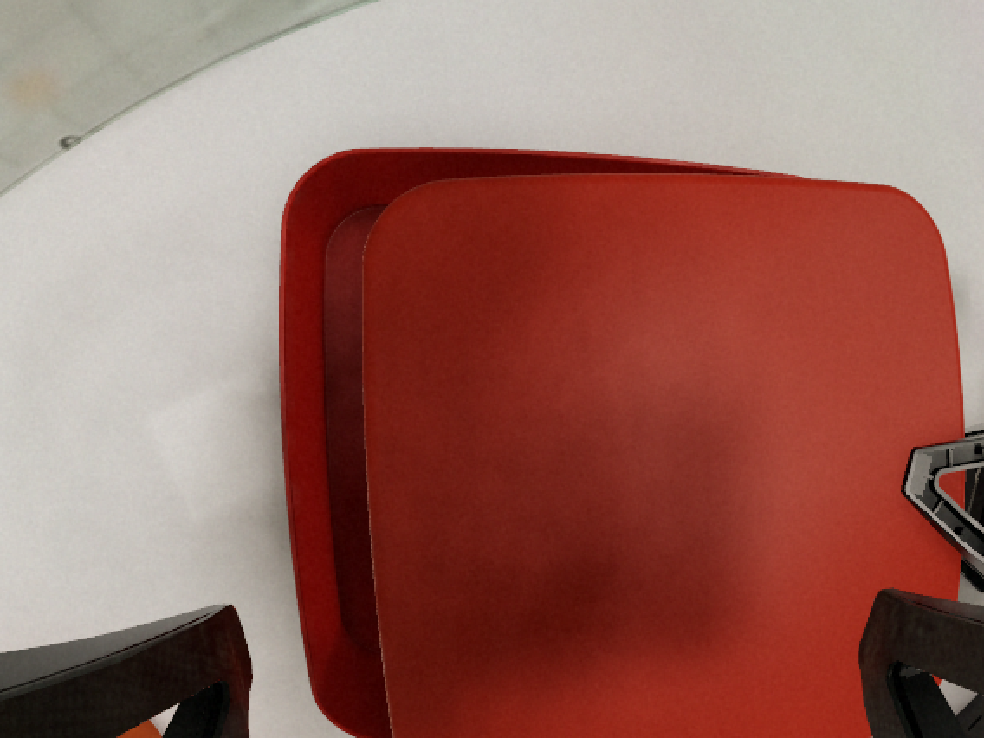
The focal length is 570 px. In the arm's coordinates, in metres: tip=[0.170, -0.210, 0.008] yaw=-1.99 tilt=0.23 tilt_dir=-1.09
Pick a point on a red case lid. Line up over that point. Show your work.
Red case lid: pixel (711, 402)
Spot straight below the gripper: (502, 526)
Error right in the image ≈ 0.053 m
Error up in the image ≈ 0.030 m
Image right, in the arm's axes = (cos(yaw), sin(yaw)) = (cos(-1.99), sin(-1.99)) = (-0.407, -0.913)
Image up, in the arm's axes = (-sin(yaw), cos(yaw)) = (0.913, -0.407)
Move = error right * image right + error up * image up = 0.053 * (-0.407, -0.913) + 0.030 * (0.913, -0.407) = (0.006, -0.061) m
New position = tip + move = (0.170, -0.210) + (0.006, -0.061) = (0.176, -0.271) m
Distance to move = sqrt(0.006^2 + (-0.061)^2) = 0.061 m
Lined up already (within 0.02 m)? 0.061 >= 0.02, so no
